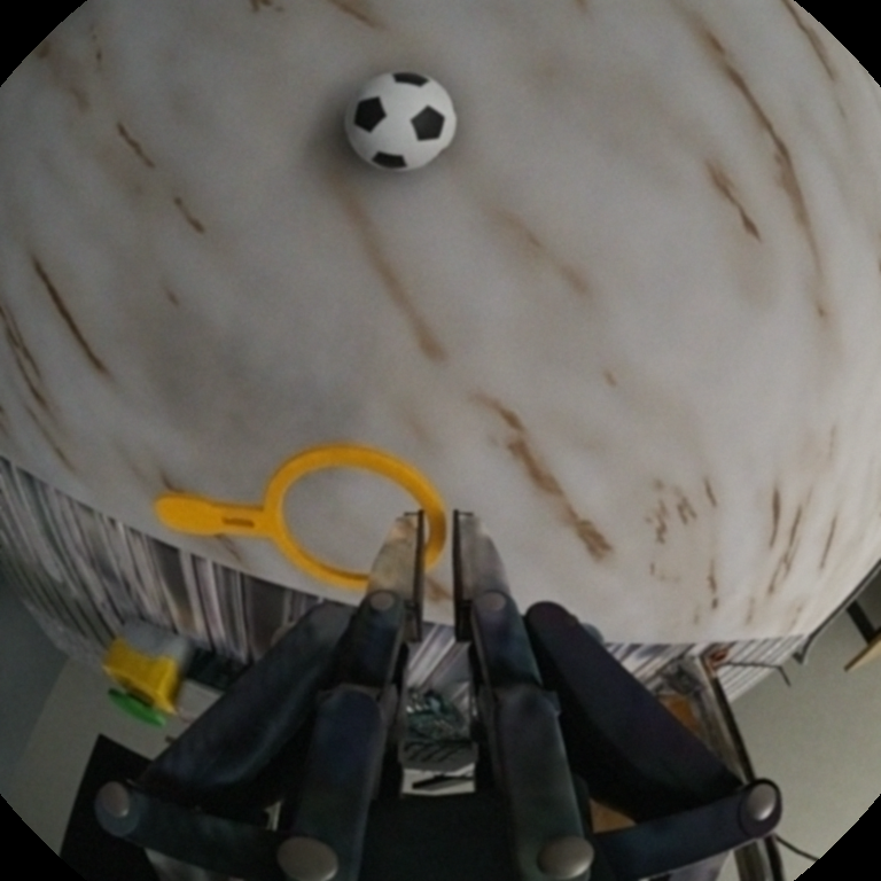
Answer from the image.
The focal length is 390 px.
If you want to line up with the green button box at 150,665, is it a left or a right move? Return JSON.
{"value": "left"}
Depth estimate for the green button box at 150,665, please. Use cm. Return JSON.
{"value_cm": 23.9}
